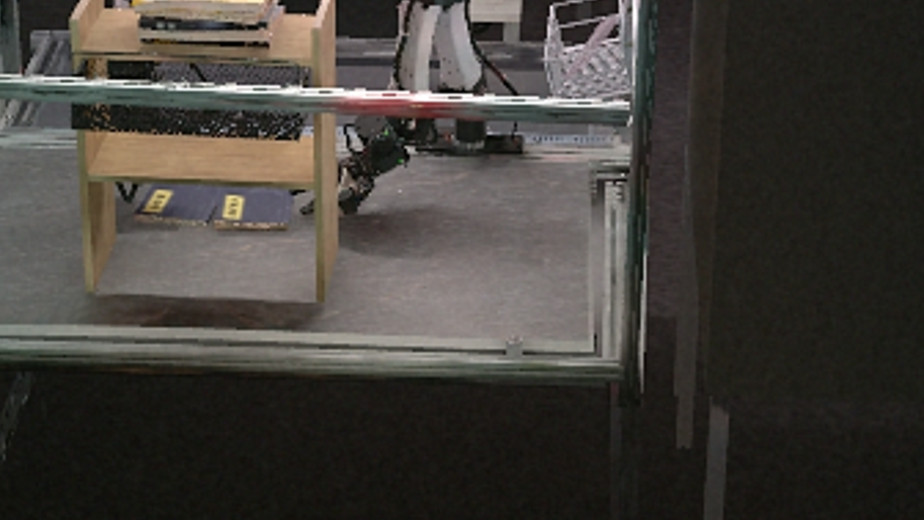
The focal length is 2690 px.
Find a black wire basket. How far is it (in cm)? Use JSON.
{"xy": [160, 125], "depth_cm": 424.4}
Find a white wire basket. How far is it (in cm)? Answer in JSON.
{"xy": [559, 61], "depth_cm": 454.2}
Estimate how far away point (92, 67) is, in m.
4.32
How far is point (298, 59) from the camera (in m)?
4.26
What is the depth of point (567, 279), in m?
4.53
